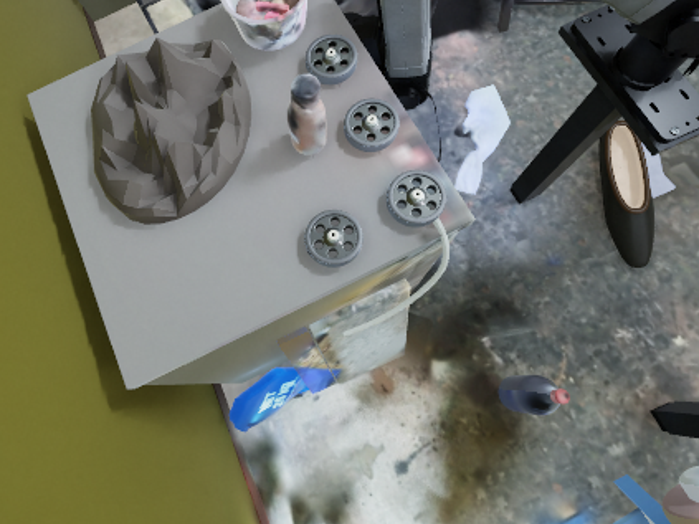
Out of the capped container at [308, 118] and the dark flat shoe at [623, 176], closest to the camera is the capped container.
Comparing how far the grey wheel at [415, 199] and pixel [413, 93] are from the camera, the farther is pixel [413, 93].
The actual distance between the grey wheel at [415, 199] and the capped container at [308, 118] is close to 123 mm.
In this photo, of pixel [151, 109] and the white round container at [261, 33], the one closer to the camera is pixel [151, 109].
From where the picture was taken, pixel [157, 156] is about 399 mm away.
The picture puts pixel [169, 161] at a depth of 394 mm.
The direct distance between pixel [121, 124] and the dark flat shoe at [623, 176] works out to 954 mm.
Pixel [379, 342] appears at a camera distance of 734 mm.
